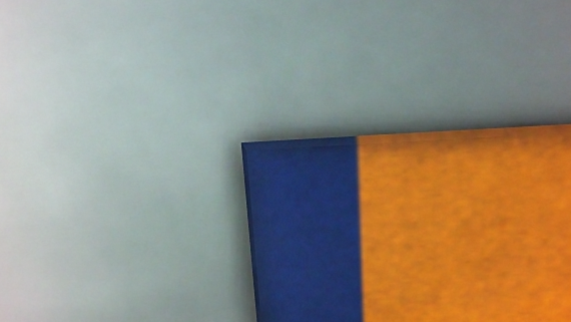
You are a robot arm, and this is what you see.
**Question:** In this picture, how far from the camera is the point at [362, 99], in centimetres? Digits only.
**Answer:** 14.4

**Question:** What's the distance to the point at [375, 90] from the camera position, in centimetres? Digits only.
**Answer:** 14.3

**Question:** What is the distance between the camera and the point at [36, 63], in centimetres? Digits only.
**Answer:** 14.3

**Question:** Need depth of the point at [499, 287] from the camera. I need it in centimetres. Digits only.
**Answer:** 15.2

**Question:** If you stretched a string from the point at [184, 234] straight to the point at [546, 174], how long would it be, in centimetres? Digits only.
**Answer:** 8.0

